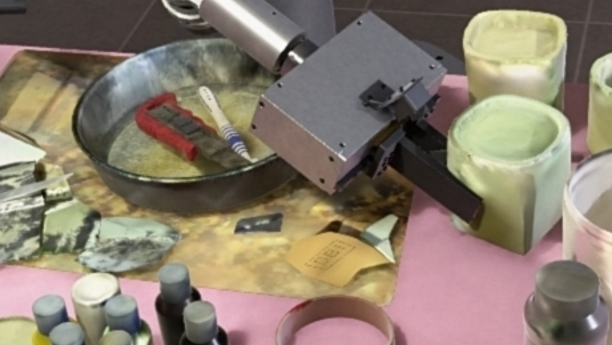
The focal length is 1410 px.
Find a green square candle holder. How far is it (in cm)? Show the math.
Location: (522, 172)
Opposite edges: (508, 94), (508, 250)
Span in pixels = 250 - 94 = 156 px
Actual span ≈ 12.0 cm
Depth = focal length * actual span / span in pixels = 1410 * 12.0 / 156 = 108.5 cm
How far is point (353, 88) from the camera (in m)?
1.086
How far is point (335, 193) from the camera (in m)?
1.162
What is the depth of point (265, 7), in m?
1.118
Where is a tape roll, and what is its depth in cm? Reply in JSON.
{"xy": [326, 305], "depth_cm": 103.2}
